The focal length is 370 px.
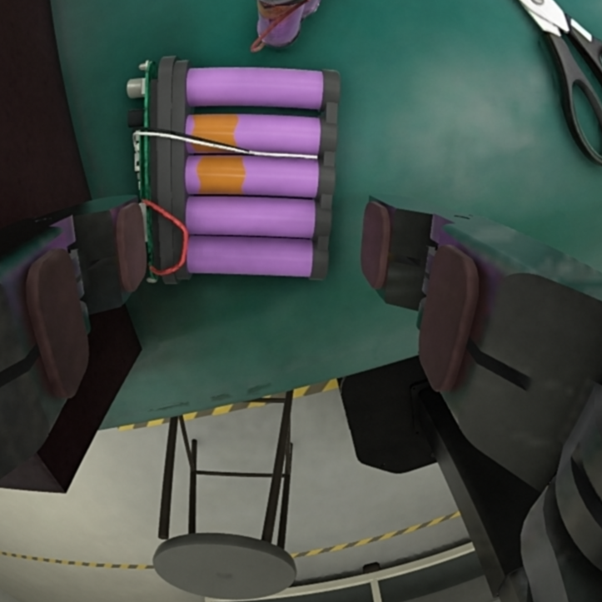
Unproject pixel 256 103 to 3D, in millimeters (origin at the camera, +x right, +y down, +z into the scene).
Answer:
(-19, -91, 151)

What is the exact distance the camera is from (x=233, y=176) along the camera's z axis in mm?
158

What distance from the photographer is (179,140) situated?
14.7 cm

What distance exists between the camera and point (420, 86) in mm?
166

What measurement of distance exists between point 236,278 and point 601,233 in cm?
26.4

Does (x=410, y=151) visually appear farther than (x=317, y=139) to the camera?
Yes

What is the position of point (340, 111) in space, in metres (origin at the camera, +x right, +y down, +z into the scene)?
(0.022, -0.096, 0.169)

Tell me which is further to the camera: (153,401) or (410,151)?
(153,401)

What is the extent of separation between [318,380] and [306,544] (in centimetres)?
175.4

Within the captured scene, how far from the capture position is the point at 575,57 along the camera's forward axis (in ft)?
0.518

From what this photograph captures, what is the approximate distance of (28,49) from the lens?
4.29 inches

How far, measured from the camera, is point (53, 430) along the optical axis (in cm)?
10.9

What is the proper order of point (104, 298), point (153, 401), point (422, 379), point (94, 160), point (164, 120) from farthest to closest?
point (422, 379) → point (153, 401) → point (94, 160) → point (164, 120) → point (104, 298)

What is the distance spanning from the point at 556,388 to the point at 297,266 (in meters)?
0.139

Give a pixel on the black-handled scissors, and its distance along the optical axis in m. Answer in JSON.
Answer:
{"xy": [554, 47], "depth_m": 0.147}

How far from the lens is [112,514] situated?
138.1 centimetres

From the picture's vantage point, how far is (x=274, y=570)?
23.39 inches

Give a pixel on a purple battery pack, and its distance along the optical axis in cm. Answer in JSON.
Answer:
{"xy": [175, 191], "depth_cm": 15.5}

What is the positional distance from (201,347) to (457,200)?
174 millimetres
